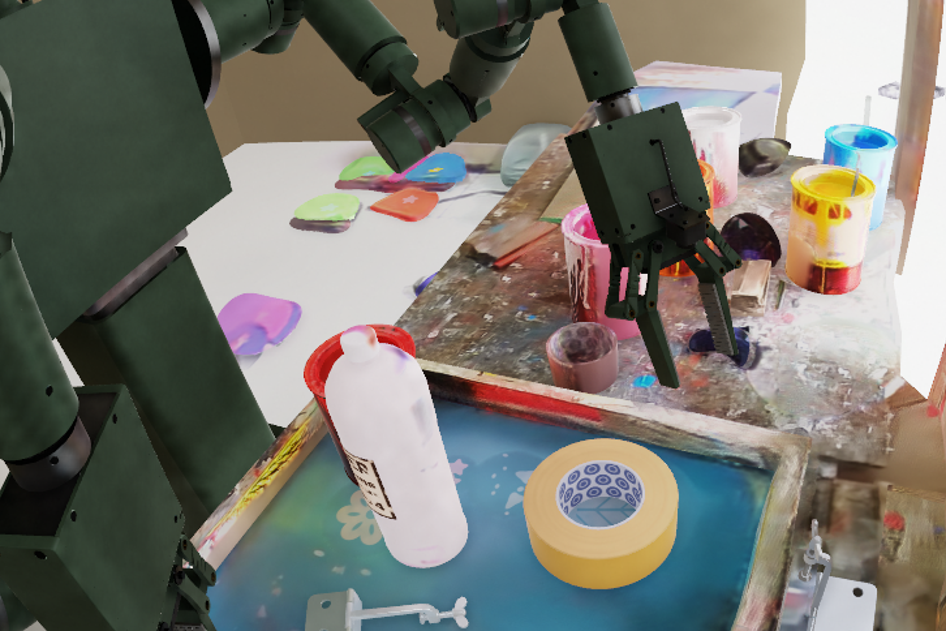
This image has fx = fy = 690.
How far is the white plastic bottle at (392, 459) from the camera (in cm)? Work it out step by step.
Real size ≈ 7.8 cm
Edges: (353, 472), (442, 443)
Apparent size = √((442 - 353)² + (472 - 443)²) = 94 px
Distance from the camera = focal length · real size / apparent size = 690 · 7.8 / 94 = 57.3 cm
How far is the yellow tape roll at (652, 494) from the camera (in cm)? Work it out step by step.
Real size ≈ 13.3 cm
Edges: (525, 513), (677, 513)
Apparent size = 677 - 525 = 152 px
Distance from the camera = focal length · real size / apparent size = 690 · 13.3 / 152 = 60.4 cm
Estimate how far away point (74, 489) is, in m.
0.23
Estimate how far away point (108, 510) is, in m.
0.25
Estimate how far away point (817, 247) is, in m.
0.83
